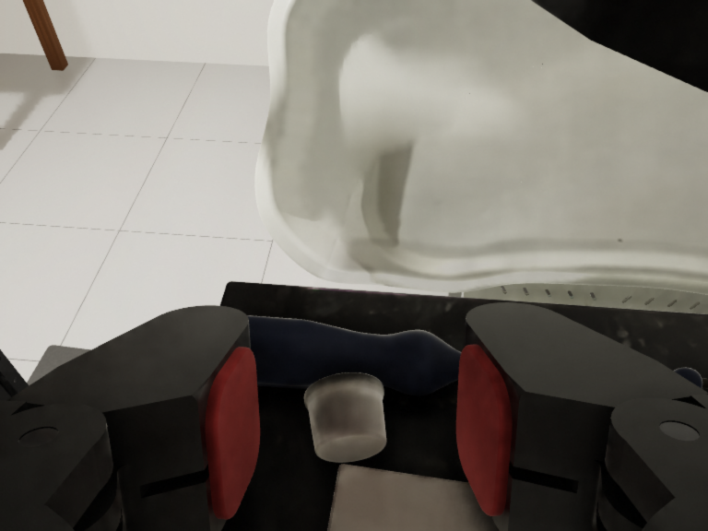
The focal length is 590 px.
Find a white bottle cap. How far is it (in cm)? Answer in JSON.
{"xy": [336, 438], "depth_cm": 16.2}
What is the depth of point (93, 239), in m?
1.695
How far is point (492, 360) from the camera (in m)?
0.130
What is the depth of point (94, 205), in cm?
179.2
